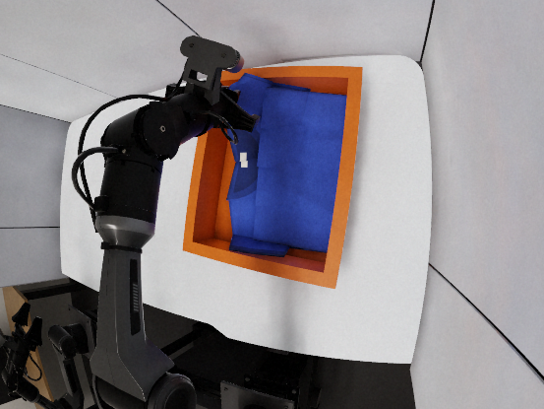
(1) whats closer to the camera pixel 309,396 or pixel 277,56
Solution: pixel 277,56
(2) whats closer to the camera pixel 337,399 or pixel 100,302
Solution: pixel 100,302
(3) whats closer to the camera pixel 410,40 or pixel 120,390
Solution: pixel 120,390
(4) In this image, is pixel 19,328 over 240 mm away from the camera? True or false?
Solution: true
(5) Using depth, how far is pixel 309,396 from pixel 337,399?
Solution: 281 mm
